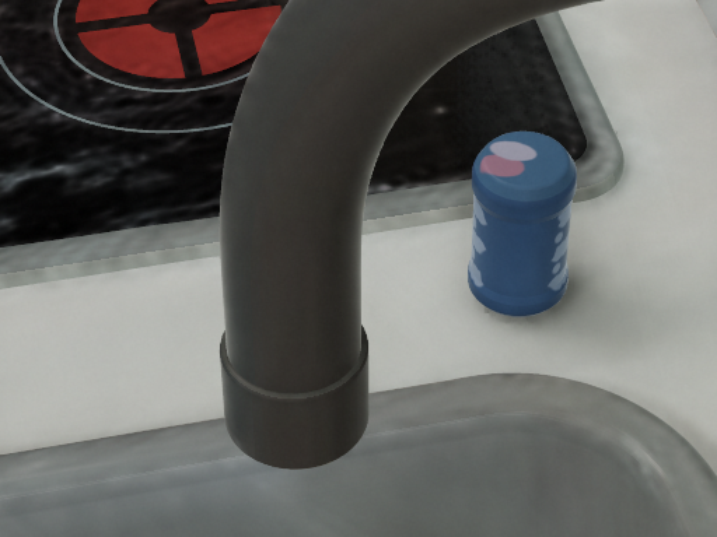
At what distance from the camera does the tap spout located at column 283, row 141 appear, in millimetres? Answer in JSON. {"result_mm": 290}
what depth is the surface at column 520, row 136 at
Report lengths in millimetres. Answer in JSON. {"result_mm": 447}
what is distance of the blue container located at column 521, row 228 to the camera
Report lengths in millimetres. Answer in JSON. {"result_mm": 442}
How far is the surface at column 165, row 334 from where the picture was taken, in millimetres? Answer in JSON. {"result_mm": 458}
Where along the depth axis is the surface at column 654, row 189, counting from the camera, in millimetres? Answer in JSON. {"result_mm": 490}
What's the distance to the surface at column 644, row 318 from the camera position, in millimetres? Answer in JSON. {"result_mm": 461}
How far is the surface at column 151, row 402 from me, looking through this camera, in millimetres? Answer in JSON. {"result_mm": 444}
